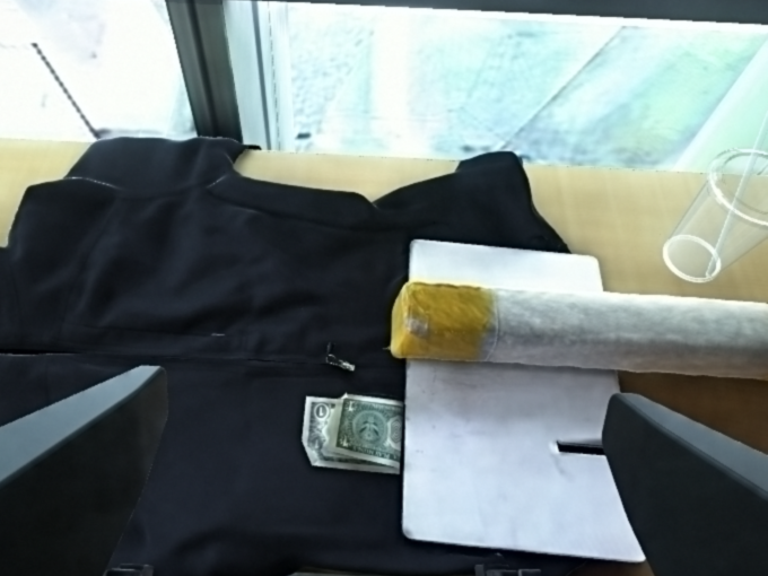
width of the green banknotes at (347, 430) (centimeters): 8.7
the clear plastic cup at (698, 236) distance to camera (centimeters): 60.5
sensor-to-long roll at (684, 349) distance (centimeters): 53.4
